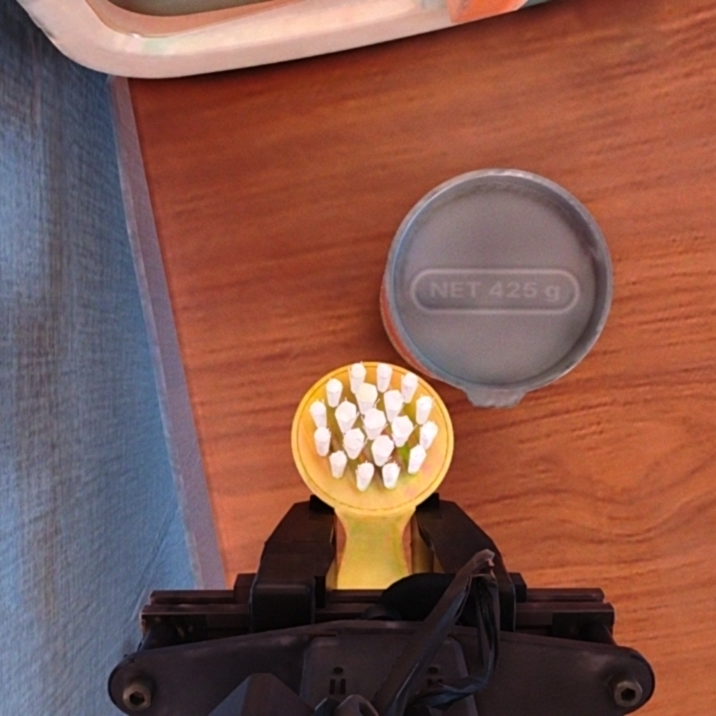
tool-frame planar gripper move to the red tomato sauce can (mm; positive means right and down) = (37, -51)
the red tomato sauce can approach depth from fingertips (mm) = 29
